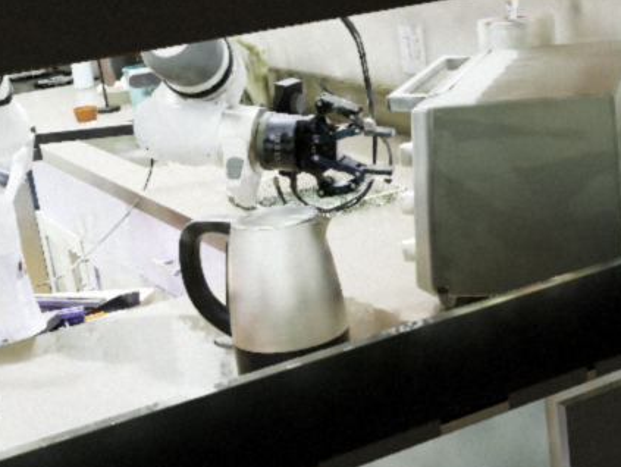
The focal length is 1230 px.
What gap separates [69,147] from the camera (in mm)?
3179

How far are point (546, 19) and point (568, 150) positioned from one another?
2.010 ft

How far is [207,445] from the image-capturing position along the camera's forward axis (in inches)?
46.07

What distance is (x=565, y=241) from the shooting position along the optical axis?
1.506 metres

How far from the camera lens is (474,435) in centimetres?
244.9

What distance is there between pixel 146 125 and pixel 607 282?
653 millimetres

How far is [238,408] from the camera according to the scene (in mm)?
1178

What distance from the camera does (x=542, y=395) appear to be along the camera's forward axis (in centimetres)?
134.1

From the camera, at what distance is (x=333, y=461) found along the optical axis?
1235 mm

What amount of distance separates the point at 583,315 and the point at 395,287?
42.7 centimetres

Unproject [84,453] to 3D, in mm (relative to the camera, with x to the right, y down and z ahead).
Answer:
(-200, 196, 1118)

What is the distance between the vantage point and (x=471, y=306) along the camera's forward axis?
129.2 centimetres

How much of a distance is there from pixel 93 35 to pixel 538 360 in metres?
0.596

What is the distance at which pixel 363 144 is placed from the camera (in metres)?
2.737

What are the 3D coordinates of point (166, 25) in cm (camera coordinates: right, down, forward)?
(-12.3, -17.9, 107.8)

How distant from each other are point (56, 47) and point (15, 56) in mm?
34

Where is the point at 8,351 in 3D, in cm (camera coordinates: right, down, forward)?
(-40.4, 16.0, 169.8)
